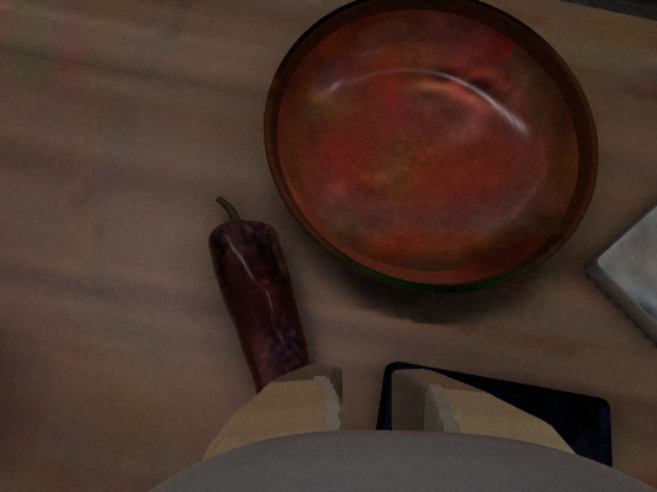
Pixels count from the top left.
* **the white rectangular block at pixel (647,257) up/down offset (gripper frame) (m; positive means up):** 0.042
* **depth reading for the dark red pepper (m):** 0.273
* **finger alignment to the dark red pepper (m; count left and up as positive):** (0.059, 0.022)
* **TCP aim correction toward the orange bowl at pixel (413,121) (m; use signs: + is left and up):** (-0.046, 0.136)
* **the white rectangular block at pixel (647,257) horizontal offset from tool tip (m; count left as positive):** -0.195
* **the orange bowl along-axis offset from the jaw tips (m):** 0.165
